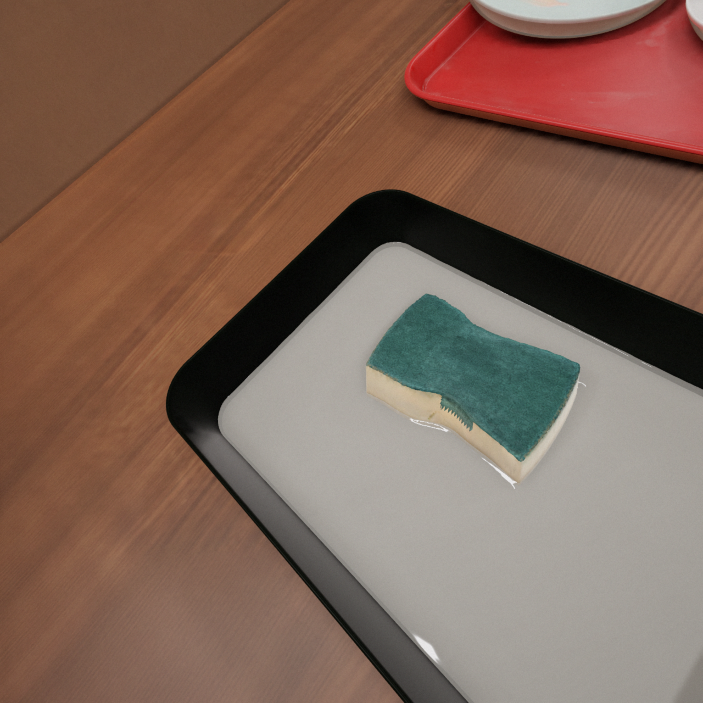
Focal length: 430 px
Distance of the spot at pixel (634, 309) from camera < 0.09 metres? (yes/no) No
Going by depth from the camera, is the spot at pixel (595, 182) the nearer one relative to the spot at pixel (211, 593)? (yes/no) No
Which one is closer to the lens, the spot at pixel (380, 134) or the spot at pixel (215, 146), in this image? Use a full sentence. Of the spot at pixel (215, 146) and the spot at pixel (380, 134), the one nearer the lens is the spot at pixel (380, 134).
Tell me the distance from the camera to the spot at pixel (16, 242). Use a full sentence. The distance between the lens and the spot at pixel (16, 242) is 0.430 metres.
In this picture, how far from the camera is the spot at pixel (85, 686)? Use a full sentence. The spot at pixel (85, 686) is at a depth of 0.209 metres.
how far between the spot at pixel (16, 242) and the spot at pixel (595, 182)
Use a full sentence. Measured point to point, the spot at pixel (16, 242) and the spot at pixel (595, 182) are 0.514 metres apart.
